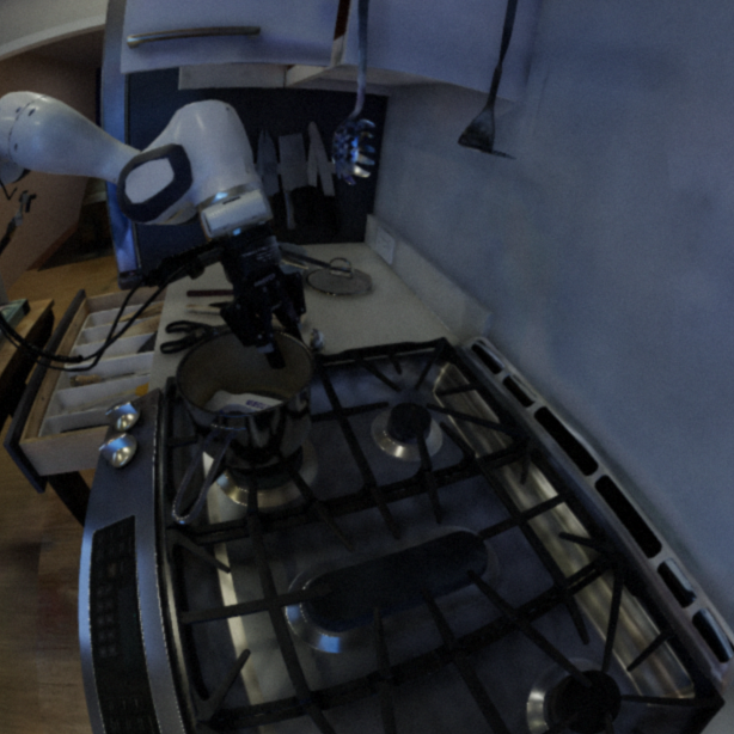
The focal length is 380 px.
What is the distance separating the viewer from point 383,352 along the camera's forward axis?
2.229ft

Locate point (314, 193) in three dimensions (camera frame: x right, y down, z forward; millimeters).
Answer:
(-168, -540, 1103)

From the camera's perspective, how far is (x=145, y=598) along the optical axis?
1.007 feet

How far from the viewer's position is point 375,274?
1049 millimetres

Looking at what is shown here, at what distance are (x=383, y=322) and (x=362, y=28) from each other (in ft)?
1.951

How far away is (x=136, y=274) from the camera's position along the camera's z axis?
1.072 meters

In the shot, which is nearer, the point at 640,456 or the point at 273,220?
the point at 640,456

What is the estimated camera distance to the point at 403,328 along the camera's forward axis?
82.7cm

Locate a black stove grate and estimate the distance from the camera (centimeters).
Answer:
(196, 686), 23.5 centimeters

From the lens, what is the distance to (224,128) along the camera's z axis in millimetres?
361

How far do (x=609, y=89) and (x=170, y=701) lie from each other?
2.870 feet

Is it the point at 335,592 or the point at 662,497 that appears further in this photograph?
the point at 662,497

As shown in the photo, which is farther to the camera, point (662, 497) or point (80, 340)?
point (80, 340)

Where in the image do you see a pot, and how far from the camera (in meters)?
[214, 354], 0.490 meters

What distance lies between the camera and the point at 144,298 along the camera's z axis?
1.060 metres

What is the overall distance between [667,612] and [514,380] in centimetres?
43.4

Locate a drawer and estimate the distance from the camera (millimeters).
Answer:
(53,447), 567 millimeters

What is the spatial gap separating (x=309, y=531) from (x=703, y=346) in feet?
1.780

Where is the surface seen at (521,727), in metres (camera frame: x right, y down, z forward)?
(0.159, 0.393, 0.258)

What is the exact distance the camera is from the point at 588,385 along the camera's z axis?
1.668ft

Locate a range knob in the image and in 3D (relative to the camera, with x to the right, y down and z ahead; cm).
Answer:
(121, 447), at (-34.5, 10.9, 45.1)
